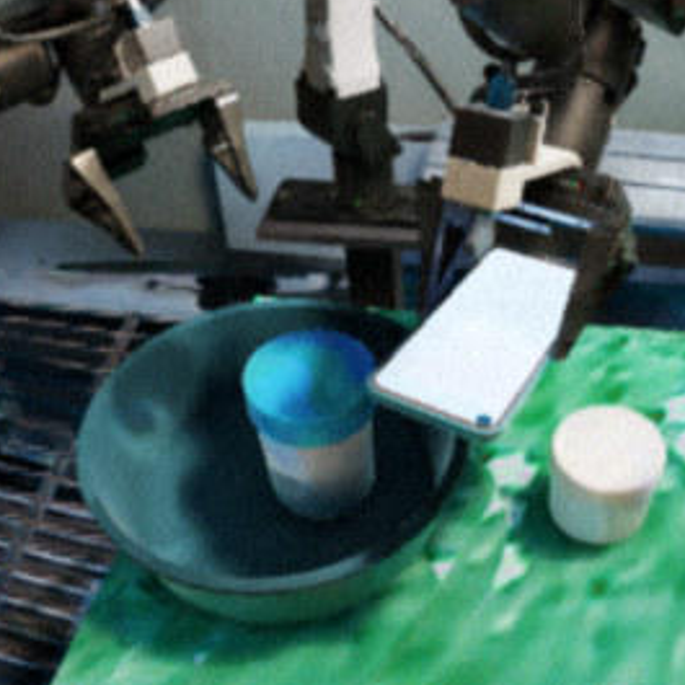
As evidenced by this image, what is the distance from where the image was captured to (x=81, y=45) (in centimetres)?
58.2

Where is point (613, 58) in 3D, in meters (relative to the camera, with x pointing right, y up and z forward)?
(0.154, 0.159, 0.449)

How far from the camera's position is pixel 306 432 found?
51.8 cm

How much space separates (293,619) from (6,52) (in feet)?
1.426

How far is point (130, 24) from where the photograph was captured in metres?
0.524

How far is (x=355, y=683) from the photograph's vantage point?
0.495 metres

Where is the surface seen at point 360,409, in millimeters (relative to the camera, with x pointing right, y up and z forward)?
(11, -41, 525)

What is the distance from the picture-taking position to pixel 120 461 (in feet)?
1.977

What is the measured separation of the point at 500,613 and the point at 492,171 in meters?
0.290

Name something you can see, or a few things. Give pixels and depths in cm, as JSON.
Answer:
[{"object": "blue lid", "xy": [290, 381], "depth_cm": 53.8}, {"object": "mobile phone", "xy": [430, 378], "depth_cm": 44.8}, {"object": "white jar", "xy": [600, 479], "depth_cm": 51.1}]

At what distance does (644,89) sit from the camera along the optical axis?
1.476 metres

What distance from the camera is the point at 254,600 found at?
0.498 meters

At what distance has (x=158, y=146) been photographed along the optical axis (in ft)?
5.895
